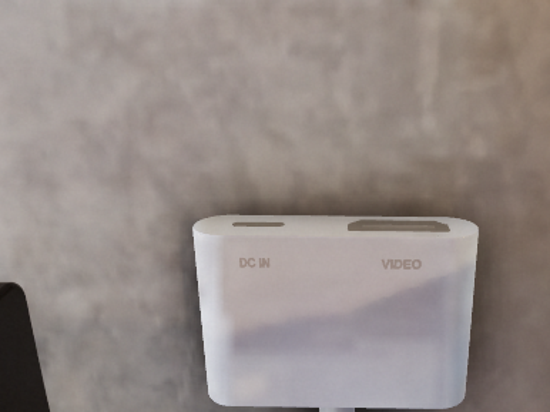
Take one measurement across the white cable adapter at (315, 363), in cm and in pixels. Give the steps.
Real size ≈ 3.6 cm
Endpoints: (205, 362), (467, 365)
Size in the image = √((467 - 205)² + (365 - 362)²) = 262 px
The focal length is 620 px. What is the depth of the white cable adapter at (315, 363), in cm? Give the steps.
Distance = focal length · real size / size in the image = 620 · 3.6 / 262 = 8.5 cm
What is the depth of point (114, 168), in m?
0.085
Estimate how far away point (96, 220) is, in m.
0.088
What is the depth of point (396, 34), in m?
0.078
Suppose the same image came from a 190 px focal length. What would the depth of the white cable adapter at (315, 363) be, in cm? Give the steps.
Distance = focal length · real size / size in the image = 190 · 3.6 / 262 = 2.6 cm
